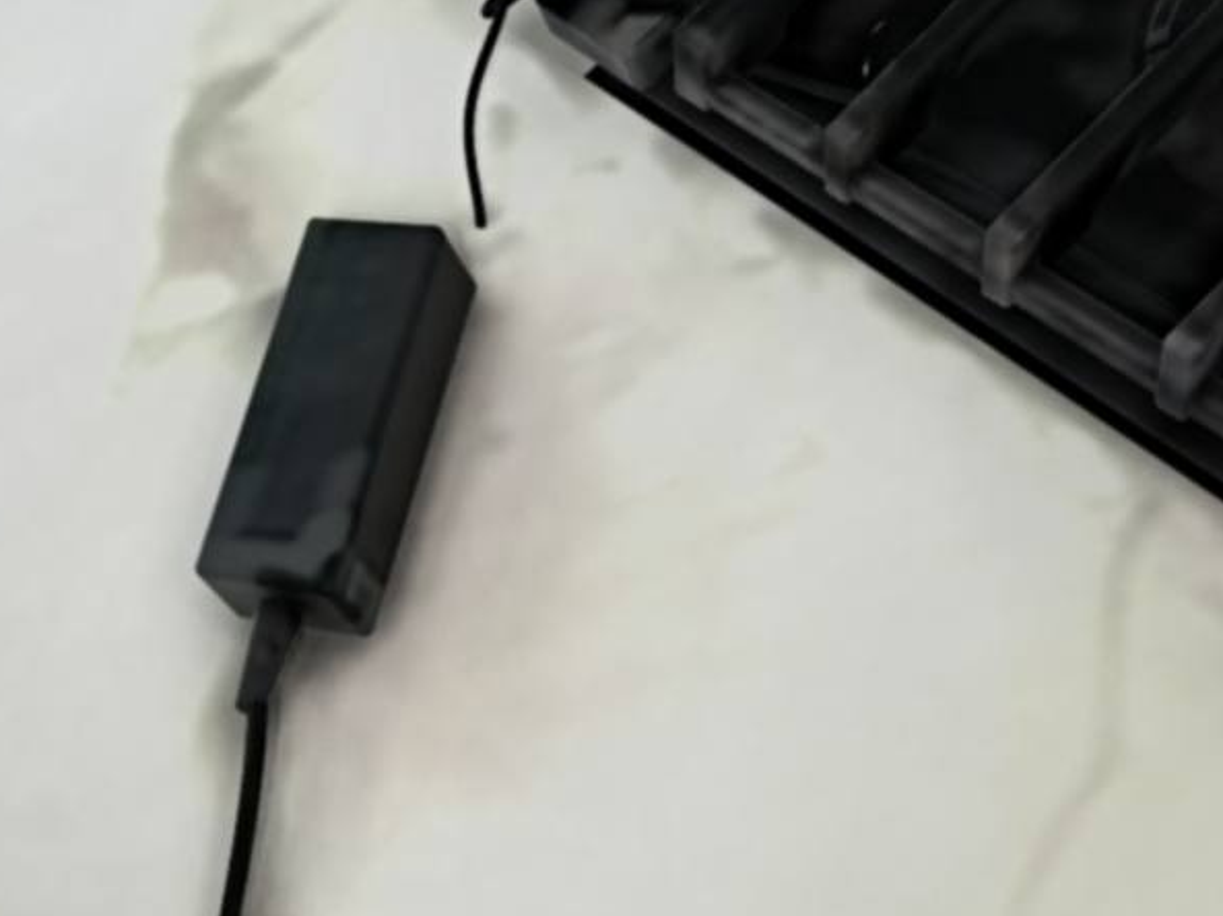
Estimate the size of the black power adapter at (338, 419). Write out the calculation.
Real size ≈ 14.8 cm
Endpoints: (253, 701), (398, 223)
Apparent size = √((398 − 253)² + (701 − 223)²) = 500 px
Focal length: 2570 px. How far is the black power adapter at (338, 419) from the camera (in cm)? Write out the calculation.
Distance = focal length × real size / apparent size = 2570 × 14.8 / 500 = 76.1 cm
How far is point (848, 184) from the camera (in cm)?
72.3
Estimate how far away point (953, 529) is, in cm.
67.5
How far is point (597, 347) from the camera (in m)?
0.749
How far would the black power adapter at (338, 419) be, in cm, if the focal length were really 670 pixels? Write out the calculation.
Distance = focal length × real size / apparent size = 670 × 14.8 / 500 = 19.8 cm
